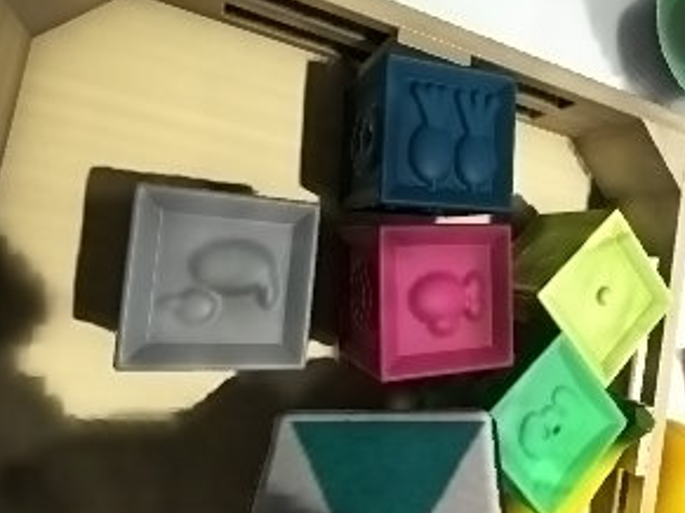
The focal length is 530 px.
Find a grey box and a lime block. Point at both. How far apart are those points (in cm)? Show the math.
Grey box: pixel (187, 314), depth ≈ 15.8 cm
Lime block: pixel (594, 283), depth ≈ 22.0 cm
Gap in the image plane ≈ 14.3 cm
Depth gap = 22.0 − 15.8 = 6.2 cm
Straight-line distance = √(gap in the image plane² + depth gap²) = √(14.3² + 6.2²) = 15.6 cm
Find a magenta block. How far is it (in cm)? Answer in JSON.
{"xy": [429, 323], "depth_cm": 18.9}
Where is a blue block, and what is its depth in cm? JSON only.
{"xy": [420, 116], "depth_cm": 19.0}
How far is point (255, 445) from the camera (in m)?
0.214
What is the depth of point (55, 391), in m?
0.188
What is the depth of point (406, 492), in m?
0.154
